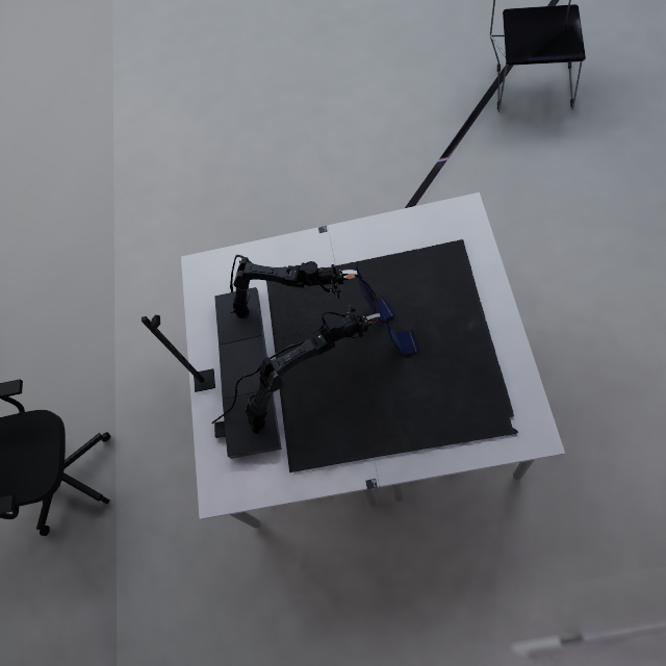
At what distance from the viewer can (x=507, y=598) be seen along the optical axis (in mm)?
3017

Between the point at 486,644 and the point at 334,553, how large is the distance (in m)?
0.845

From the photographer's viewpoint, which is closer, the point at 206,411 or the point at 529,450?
the point at 529,450

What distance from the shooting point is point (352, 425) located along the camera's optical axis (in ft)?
8.951

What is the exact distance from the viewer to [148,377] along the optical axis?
3.781 meters

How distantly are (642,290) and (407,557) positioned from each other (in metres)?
2.031

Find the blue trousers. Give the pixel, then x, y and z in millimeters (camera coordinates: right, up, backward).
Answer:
(410, 347), at (356, -65, -2836)

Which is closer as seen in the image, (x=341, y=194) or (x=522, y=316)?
(x=522, y=316)

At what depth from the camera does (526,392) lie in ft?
8.847

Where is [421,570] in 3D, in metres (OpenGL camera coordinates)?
(0.450, -1.202, -3.121)

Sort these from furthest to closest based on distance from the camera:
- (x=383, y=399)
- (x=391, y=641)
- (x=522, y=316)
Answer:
(x=522, y=316) → (x=391, y=641) → (x=383, y=399)

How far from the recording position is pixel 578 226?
3.815 m

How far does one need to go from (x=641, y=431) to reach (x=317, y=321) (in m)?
1.821

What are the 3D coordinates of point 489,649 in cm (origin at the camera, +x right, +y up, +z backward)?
(74.5, -150.8, -293.7)

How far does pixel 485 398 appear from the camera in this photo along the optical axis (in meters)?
2.698

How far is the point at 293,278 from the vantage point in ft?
8.224

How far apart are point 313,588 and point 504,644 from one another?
0.955 metres

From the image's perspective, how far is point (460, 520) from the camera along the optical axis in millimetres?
3195
